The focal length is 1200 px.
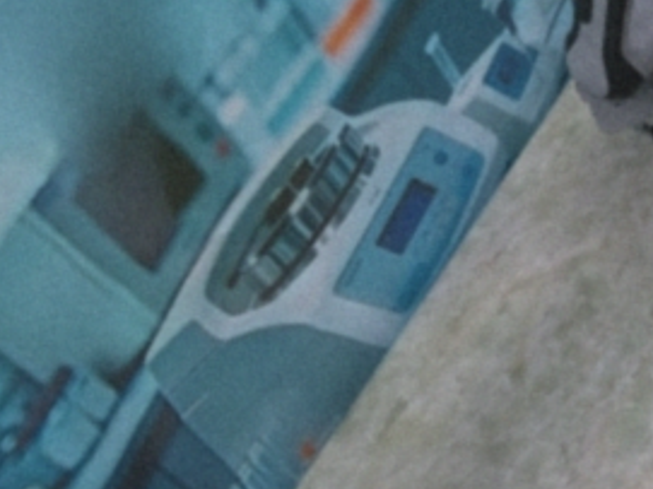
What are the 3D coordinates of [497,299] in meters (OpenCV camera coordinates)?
(0.256, 0.082, 1.776)

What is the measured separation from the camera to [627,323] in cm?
157.8

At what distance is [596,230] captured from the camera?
1.75m

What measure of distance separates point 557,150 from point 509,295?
30.0 centimetres

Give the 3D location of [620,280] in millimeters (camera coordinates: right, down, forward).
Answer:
(409, 49, 1642)

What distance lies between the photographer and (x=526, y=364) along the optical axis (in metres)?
1.65

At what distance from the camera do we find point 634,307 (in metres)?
1.59

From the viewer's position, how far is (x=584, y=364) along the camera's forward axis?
5.175 ft

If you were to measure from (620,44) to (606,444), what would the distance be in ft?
1.66

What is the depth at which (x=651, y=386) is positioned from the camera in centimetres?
148.0

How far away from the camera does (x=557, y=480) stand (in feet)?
4.83

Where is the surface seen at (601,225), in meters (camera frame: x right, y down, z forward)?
(0.405, -0.029, 1.745)

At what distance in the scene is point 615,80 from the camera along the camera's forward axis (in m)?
1.29

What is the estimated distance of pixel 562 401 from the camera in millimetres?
1558
